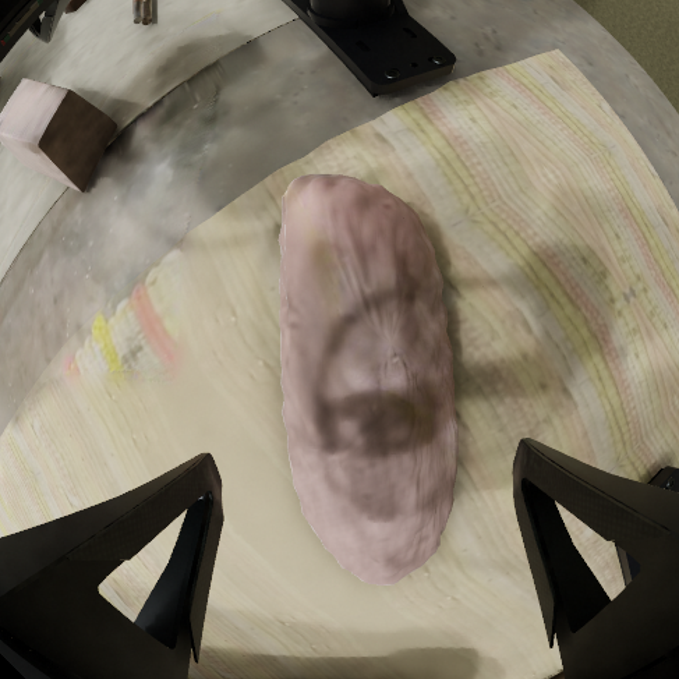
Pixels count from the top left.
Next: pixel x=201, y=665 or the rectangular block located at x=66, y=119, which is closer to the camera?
the rectangular block located at x=66, y=119
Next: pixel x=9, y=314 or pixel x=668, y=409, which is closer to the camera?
pixel x=668, y=409
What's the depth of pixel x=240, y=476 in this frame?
about 18.9 cm
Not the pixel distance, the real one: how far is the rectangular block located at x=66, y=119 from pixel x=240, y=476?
about 28.1 cm
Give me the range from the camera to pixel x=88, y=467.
about 19.9 cm
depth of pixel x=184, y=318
about 19.5 cm
